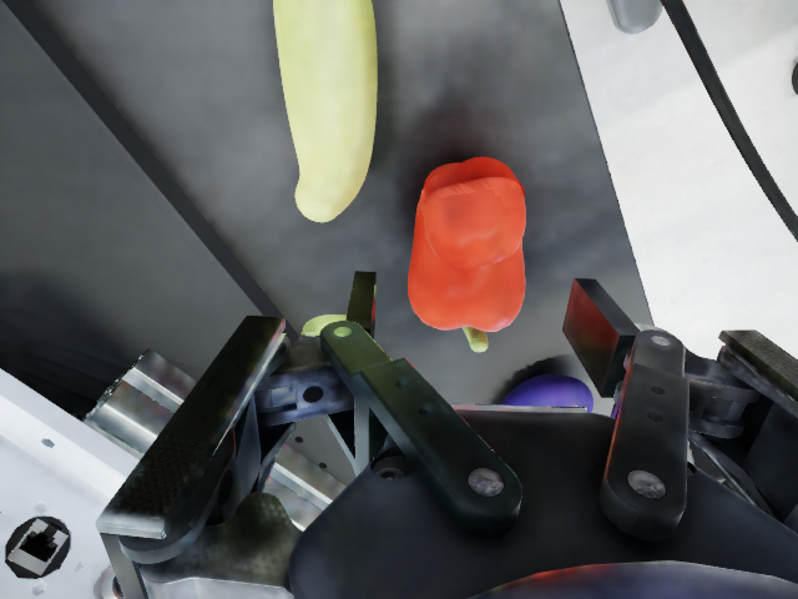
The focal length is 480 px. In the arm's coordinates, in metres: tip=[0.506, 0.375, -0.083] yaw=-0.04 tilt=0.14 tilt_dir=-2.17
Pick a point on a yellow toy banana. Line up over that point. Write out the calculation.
Yellow toy banana: pixel (331, 164)
Where the gripper would land: (469, 280)
Error right in the image ≈ -0.050 m
Error up in the image ≈ 0.041 m
Image right, in the arm's axes = (cos(yaw), sin(yaw)) = (cos(-0.04), sin(-0.04)) = (0.999, -0.040)
Image up, in the arm's axes = (-sin(yaw), cos(yaw)) = (0.040, 0.999)
Move = error right × image right + error up × image up = -0.050 × (0.999, -0.040) + 0.041 × (0.040, 0.999) = (-0.048, 0.043) m
Goal = tip + move = (0.506, 0.375) + (-0.048, 0.043) = (0.458, 0.418) m
Length of the move = √((-0.048)² + 0.043²) = 0.064 m
Lined up already (within 0.02 m)? 0.064 ≥ 0.02, so no
